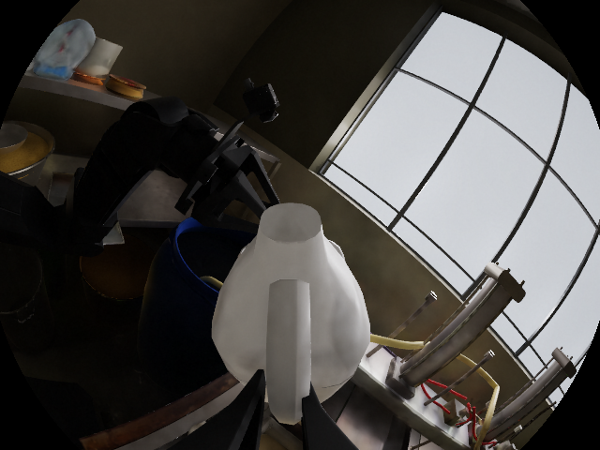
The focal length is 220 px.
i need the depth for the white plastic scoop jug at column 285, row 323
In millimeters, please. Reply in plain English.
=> Seen from the camera, the white plastic scoop jug at column 285, row 323 lies at a depth of 83 mm.
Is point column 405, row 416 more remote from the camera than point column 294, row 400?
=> yes
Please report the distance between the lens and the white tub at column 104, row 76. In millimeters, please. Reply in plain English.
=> From the lens, the white tub at column 104, row 76 is about 374 mm away.
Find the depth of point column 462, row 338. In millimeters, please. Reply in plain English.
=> Point column 462, row 338 has a depth from the camera of 332 mm.
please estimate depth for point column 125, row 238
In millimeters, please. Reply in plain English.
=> Looking through the camera, point column 125, row 238 is about 1168 mm away.
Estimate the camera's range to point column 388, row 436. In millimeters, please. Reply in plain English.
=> From where the picture was taken, point column 388, row 436 is about 326 mm away.
